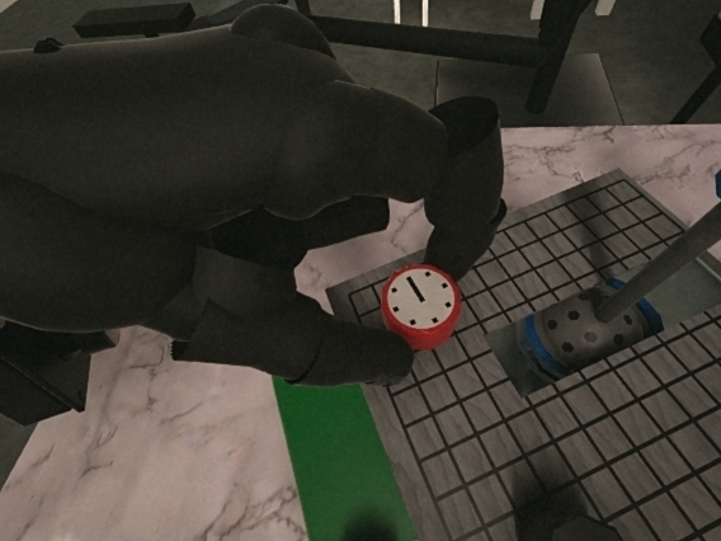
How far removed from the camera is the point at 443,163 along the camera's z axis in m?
0.090

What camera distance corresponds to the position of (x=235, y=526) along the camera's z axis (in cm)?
21.5

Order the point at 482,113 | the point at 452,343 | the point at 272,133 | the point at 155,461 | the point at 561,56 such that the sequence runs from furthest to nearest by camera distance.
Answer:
the point at 561,56 > the point at 155,461 > the point at 452,343 > the point at 482,113 > the point at 272,133

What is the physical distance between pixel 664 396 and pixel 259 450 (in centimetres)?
22.6

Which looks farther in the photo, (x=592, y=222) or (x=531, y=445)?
(x=592, y=222)

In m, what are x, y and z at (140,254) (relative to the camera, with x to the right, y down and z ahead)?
(-0.047, -0.003, 0.073)

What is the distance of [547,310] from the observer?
0.536ft

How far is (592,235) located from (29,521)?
1.267 feet

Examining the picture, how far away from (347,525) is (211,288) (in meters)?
0.166

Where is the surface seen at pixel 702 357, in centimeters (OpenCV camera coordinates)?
(13.2, 3.4, 12.6)

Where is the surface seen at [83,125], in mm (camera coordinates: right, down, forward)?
(-53, -28, 66)

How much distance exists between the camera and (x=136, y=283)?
0.243 feet

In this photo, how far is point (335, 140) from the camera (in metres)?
0.073

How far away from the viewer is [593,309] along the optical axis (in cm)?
15.1

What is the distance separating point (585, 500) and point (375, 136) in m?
0.134

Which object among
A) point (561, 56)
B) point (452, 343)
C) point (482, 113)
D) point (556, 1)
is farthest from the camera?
point (561, 56)

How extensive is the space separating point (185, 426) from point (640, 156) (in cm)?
45.4

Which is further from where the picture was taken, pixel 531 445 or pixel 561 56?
pixel 561 56

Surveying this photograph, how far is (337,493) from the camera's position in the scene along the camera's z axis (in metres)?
0.189

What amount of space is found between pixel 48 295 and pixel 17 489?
0.293m

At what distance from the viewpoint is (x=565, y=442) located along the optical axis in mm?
120

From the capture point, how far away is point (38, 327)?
0.072 metres

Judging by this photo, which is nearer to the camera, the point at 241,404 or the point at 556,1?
the point at 241,404
